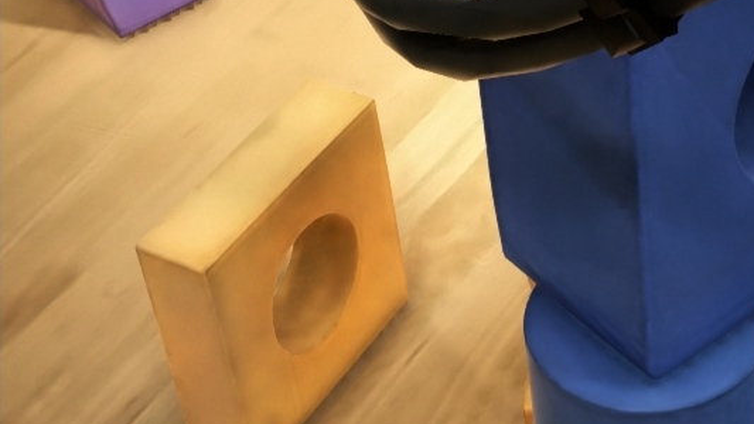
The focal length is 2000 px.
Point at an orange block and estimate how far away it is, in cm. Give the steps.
Position in the image: (258, 361)
Edges: (174, 380), (387, 167)
Span in the image = sqrt((387 - 174)^2 + (380 - 167)^2) = 301 px
True span ≈ 8.1 cm
Depth = focal length * true span / span in the image = 2000 * 8.1 / 301 = 53.8 cm
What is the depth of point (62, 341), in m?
0.580
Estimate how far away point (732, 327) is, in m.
0.301
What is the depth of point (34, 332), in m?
0.583
